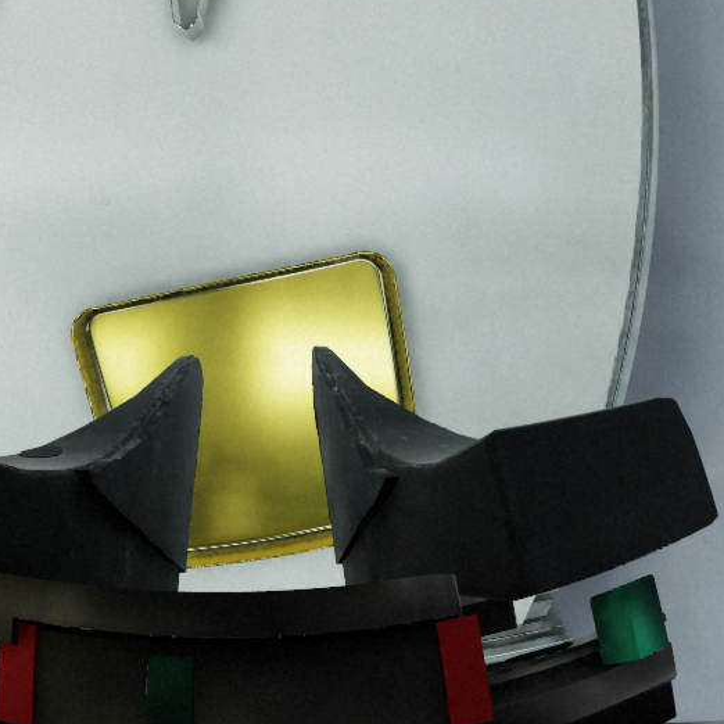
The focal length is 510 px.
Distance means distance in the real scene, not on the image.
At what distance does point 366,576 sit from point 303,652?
0.068 metres

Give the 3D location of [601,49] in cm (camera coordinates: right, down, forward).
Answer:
(16.4, -18.4, 26.2)

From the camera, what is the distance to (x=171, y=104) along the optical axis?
22.6 cm

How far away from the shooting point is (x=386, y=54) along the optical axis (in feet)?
0.786

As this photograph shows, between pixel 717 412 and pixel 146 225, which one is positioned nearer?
pixel 146 225

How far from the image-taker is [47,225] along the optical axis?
23.2cm

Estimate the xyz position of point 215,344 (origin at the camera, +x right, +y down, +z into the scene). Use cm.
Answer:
(-7.8, -0.8, 26.9)

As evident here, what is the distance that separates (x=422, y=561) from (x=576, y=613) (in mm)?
476

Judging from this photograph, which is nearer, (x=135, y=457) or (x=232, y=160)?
(x=135, y=457)

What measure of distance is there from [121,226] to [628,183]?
1.021 ft

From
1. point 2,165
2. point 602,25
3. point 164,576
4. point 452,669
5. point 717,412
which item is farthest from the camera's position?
point 717,412

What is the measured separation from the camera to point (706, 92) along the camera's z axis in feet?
0.915

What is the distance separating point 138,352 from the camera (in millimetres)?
262

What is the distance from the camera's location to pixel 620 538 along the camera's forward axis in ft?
0.115

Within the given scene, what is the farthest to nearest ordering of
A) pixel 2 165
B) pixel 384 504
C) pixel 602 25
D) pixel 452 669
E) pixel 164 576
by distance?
1. pixel 602 25
2. pixel 2 165
3. pixel 164 576
4. pixel 384 504
5. pixel 452 669

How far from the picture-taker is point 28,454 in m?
0.066

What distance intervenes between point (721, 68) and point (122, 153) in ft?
1.300

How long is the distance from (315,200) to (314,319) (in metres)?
0.064

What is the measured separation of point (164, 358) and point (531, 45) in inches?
11.07

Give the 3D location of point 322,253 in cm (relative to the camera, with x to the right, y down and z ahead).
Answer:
(-2.1, -5.7, 26.7)

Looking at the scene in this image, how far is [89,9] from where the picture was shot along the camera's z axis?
0.198m

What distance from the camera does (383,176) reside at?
26.0 cm
